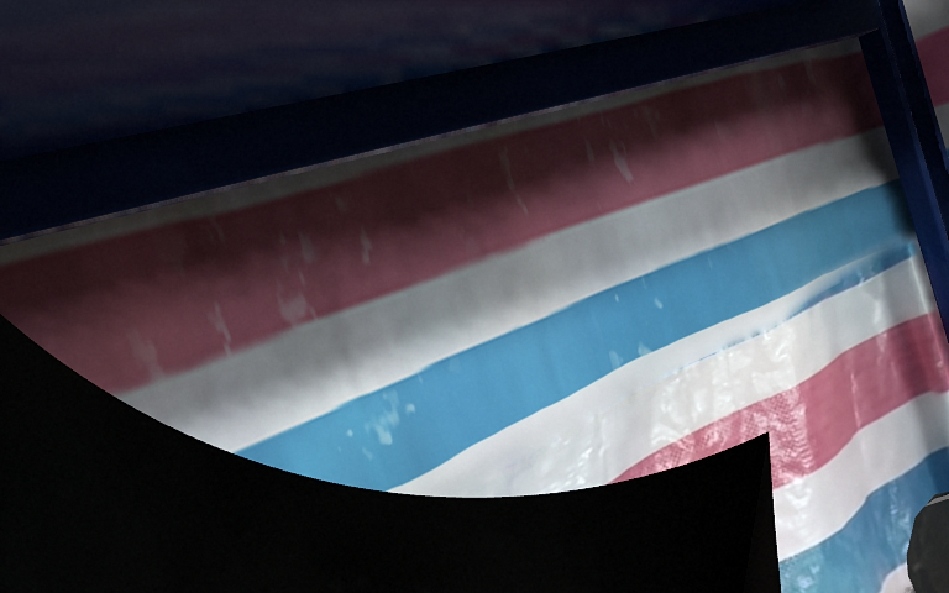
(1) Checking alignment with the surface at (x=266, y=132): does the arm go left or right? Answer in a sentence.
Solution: Aligning the TCP with the surface at (x=266, y=132) requires a shift to the left.
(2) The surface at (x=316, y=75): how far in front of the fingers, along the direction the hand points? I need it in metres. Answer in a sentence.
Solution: To be level with the surface at (x=316, y=75), the gripper must still advance 0.400 metres.
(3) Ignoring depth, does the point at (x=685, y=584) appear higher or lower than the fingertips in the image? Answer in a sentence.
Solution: The point at (x=685, y=584) is lower in the image.
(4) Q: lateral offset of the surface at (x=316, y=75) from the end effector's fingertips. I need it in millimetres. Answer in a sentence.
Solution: To be in line with the surface at (x=316, y=75), the fingertips should slide 99 millimetres left.
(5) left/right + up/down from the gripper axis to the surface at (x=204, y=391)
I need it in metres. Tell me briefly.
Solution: It's 0.168 metres left and 0.194 metres down.
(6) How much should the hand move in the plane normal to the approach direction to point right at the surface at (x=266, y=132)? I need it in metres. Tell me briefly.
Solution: The gripper should go 0.135 metres left and 0.061 metres down.
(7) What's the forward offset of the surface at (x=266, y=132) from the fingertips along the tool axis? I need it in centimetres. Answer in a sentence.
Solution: The gripper's remaining advance to be level with the surface at (x=266, y=132) is 42.3 centimetres.
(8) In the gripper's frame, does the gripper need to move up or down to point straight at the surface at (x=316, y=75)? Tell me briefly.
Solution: Go down.
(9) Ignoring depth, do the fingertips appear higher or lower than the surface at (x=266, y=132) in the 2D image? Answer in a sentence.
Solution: The fingertips are lower in the 2D image.
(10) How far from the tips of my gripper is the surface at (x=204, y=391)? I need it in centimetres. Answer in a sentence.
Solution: The straight-line distance between the gripper tips and the surface at (x=204, y=391) is 43.6 centimetres.
